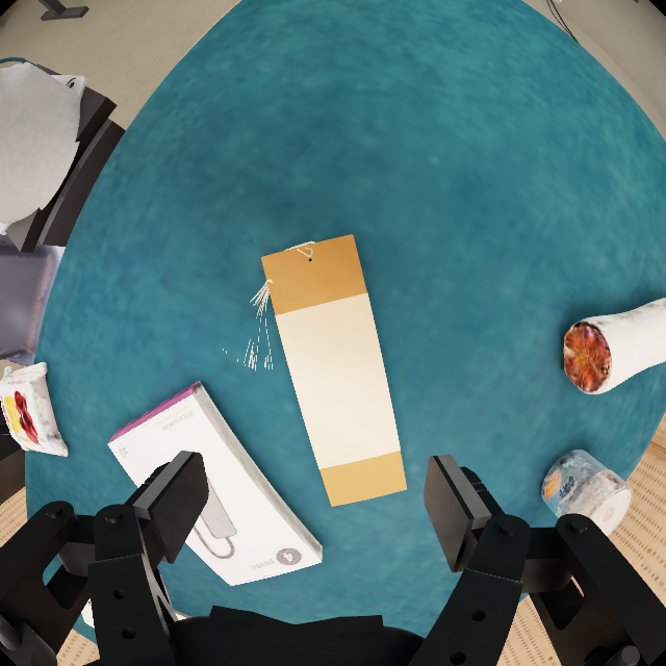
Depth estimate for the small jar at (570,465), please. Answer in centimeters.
22.8 cm.

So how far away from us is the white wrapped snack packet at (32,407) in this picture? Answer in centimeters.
20.6 cm.

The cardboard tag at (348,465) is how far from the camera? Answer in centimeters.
24.2 cm.

